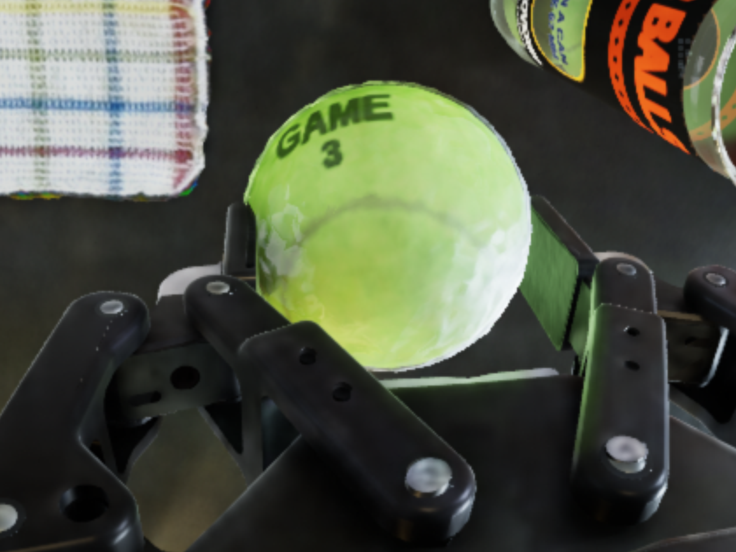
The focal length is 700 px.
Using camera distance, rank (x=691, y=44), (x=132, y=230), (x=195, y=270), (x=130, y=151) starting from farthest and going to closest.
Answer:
1. (x=132, y=230)
2. (x=130, y=151)
3. (x=691, y=44)
4. (x=195, y=270)

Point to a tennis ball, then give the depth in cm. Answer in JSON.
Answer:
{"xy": [417, 260], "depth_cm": 13.5}

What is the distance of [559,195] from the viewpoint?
45.1cm

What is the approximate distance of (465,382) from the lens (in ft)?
0.344

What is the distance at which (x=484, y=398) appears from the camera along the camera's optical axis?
0.100 m

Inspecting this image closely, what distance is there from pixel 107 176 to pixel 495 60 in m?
0.240

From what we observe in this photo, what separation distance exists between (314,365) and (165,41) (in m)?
0.313

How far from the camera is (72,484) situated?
7.6 centimetres

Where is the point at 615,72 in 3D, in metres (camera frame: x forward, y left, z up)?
(0.250, -0.097, 0.075)

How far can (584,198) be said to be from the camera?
0.456m

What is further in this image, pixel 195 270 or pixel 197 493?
pixel 197 493

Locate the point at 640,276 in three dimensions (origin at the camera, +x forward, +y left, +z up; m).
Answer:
(0.129, -0.053, -0.001)

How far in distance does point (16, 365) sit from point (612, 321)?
440 mm

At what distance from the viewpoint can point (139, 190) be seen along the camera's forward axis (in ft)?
1.294

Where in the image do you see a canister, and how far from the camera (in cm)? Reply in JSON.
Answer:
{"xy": [652, 30], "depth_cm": 22.1}

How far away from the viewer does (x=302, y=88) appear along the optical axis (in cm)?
38.5

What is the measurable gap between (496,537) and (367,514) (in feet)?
0.051

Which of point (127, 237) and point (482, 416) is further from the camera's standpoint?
point (127, 237)

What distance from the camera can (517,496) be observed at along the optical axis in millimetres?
83
